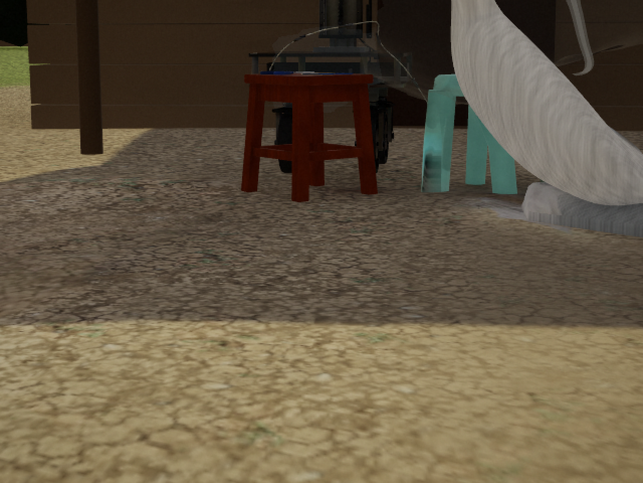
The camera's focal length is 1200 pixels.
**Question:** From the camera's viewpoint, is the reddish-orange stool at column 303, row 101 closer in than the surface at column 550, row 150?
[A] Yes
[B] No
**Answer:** B

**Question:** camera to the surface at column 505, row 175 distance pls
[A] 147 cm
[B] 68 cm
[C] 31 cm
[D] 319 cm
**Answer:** D

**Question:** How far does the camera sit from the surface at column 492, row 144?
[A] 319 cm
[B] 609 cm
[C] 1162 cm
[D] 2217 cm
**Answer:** A

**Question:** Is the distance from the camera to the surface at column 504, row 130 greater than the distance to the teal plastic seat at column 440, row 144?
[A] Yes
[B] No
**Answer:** B

